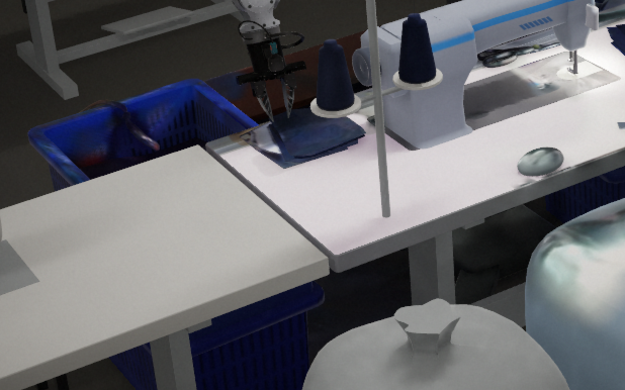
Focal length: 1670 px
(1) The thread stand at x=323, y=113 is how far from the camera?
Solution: Close to 2.91 metres.
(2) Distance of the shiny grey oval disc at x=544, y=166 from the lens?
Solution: I'd say 3.17 metres.
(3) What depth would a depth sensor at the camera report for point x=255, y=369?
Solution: Maybe 3.70 metres.
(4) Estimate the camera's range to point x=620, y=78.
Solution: It's 3.50 metres away.
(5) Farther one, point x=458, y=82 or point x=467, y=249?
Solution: Point x=467, y=249 is more distant.
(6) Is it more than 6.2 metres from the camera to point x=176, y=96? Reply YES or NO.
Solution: NO
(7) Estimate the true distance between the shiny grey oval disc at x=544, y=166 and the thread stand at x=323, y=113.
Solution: Somewhere around 0.51 metres.
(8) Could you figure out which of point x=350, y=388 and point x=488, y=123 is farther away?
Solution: That's point x=488, y=123.
